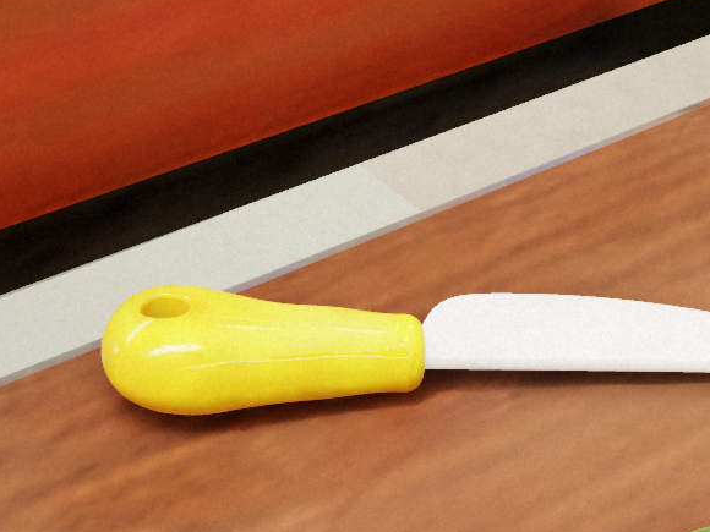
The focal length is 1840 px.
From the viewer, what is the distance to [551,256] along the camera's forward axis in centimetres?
36.0

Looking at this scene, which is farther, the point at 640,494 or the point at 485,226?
the point at 485,226

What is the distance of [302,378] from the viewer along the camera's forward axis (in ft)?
1.027

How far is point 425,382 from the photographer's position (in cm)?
32.8

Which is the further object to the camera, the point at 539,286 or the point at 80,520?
the point at 539,286

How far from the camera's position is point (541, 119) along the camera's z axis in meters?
1.748

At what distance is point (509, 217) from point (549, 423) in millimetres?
65

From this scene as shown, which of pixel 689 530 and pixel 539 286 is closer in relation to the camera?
pixel 689 530

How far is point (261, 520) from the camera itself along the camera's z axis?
0.980 ft

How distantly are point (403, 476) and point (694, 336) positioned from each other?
0.063 metres

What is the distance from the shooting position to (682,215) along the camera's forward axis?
37.1 centimetres

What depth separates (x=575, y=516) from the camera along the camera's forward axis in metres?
0.299

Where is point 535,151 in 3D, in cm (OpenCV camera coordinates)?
(16.7, -10.7, 170.1)

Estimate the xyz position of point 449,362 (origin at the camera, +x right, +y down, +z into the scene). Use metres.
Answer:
(0.017, 0.017, 0.321)

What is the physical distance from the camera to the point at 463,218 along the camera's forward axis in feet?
1.216

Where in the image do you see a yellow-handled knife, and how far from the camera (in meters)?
[179,349], 0.308 meters

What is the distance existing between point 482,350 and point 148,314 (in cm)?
5.9

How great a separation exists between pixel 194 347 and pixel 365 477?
36 millimetres
